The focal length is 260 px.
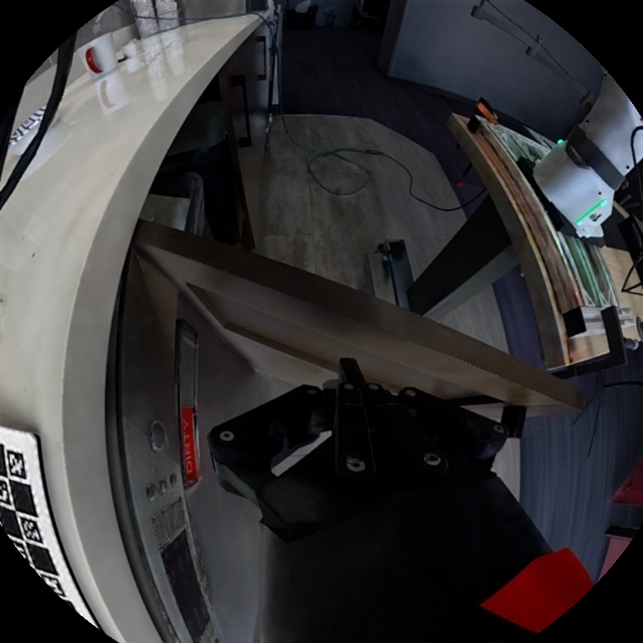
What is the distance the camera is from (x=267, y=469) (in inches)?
3.09

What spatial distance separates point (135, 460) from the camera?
0.418 feet

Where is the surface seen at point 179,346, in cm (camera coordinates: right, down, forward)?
(-14.1, 2.4, 23.3)

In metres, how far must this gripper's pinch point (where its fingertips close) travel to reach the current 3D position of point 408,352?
0.046

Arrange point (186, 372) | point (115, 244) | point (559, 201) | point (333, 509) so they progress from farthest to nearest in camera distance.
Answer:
point (559, 201), point (186, 372), point (115, 244), point (333, 509)

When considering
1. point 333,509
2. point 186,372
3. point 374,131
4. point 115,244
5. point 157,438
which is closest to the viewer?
point 333,509

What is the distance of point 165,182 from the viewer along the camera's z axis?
534 millimetres

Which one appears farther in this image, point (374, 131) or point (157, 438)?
point (374, 131)

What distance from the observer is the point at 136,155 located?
0.141 meters

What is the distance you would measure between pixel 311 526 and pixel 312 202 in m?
1.336

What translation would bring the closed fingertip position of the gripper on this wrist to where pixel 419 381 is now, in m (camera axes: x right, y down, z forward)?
(0.096, 0.035, 0.109)

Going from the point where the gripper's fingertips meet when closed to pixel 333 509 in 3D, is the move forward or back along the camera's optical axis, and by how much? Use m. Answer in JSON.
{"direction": "back", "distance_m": 0.114}

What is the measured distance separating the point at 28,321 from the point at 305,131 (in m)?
1.869

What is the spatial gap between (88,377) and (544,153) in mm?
907

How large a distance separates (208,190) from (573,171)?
0.957m

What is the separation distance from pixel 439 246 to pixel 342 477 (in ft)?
4.463

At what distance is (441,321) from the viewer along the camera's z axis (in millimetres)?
1075

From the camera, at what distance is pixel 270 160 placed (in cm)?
130.9

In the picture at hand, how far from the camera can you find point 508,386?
0.163 meters

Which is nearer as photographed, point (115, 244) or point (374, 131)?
point (115, 244)

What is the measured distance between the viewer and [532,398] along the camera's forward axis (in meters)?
0.167

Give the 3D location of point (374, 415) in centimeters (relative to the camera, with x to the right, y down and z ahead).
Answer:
(2.3, 4.1, 10.6)

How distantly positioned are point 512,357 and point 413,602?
189 mm

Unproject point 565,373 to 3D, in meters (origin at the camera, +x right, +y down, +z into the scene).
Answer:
(0.448, 0.096, 0.326)

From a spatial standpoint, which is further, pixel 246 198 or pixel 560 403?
pixel 246 198

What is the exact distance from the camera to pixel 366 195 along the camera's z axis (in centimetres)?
127.2

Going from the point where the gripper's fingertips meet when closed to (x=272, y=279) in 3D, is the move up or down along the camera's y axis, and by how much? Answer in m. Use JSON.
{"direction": "up", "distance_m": 0.060}
